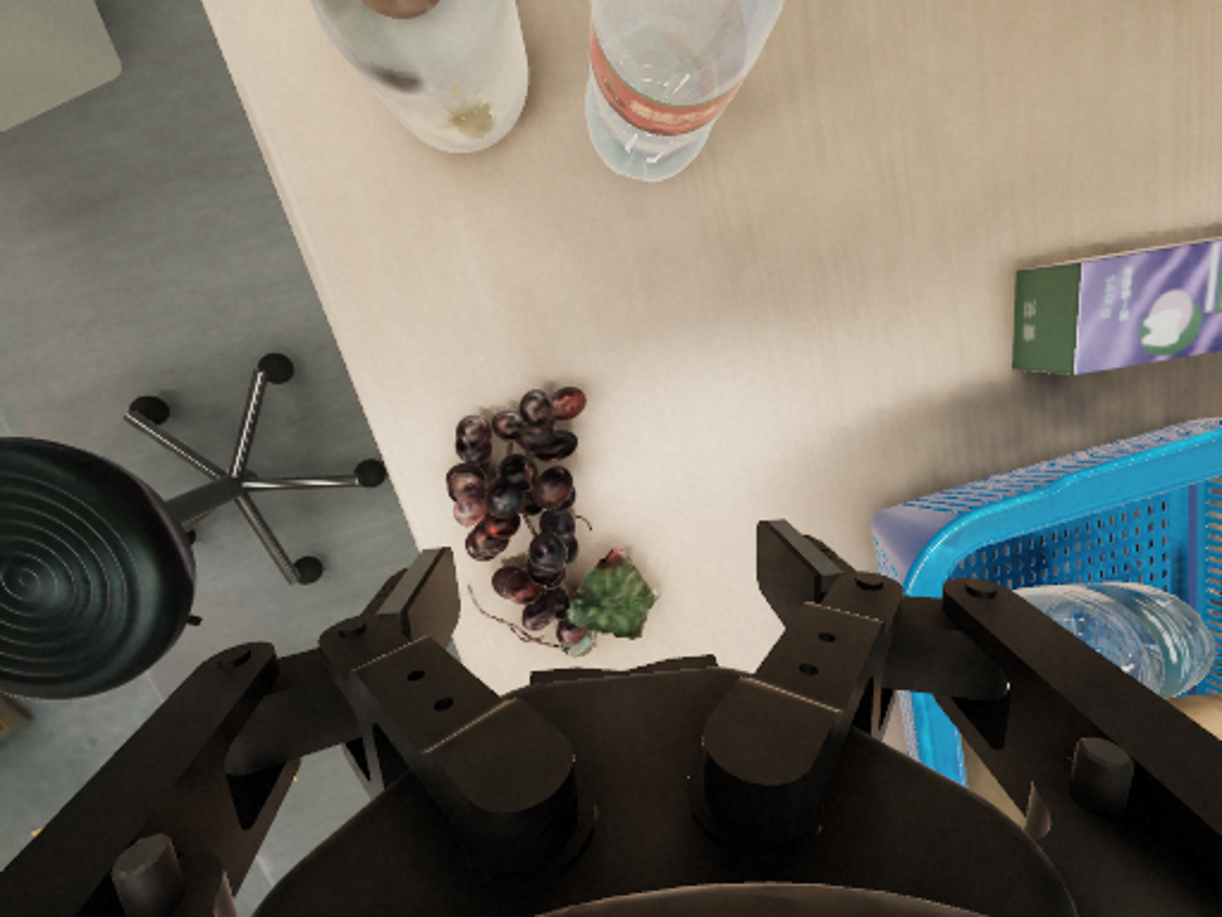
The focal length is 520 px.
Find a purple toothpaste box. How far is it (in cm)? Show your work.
Pixel: (1158, 299)
Opposite edges: (1109, 255), (1127, 365)
Apparent size = sqrt((1127 - 1109)^2 + (365 - 255)^2) = 111 px
Physical size: about 5.6 cm
Depth = focal length * physical size / apparent size = 520 * 5.6 / 111 = 26.2 cm
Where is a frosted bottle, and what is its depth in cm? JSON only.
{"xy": [457, 89], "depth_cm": 19.3}
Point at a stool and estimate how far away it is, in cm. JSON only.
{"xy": [118, 602], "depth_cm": 59.6}
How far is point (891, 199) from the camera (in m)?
0.276
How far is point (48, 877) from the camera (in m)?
0.055
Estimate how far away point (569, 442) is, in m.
0.281
